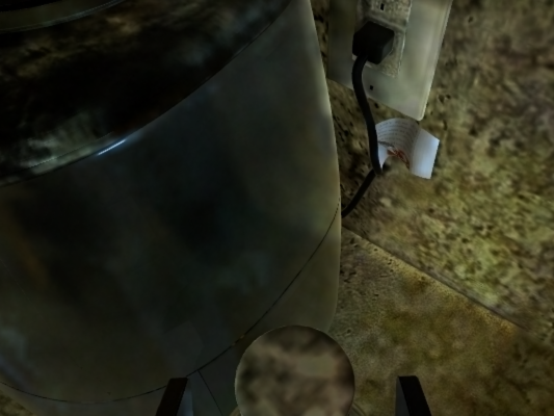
1. What is the distance between the camera and pixel [448, 191] in inches? Answer in JSON.
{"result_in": 16}
2. Could you estimate how far pixel [412, 197] is from the camera in inches? Answer in JSON.
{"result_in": 17}
3. Is pixel [413, 323] at less than 7 inches from the camera? Answer in JSON.
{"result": false}
4. What distance separates pixel [87, 23] from the camera in inches? Answer in JSON.
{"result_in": 8}
5. How far away from the viewer does pixel [57, 91] sit in inches? Answer in JSON.
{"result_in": 7}
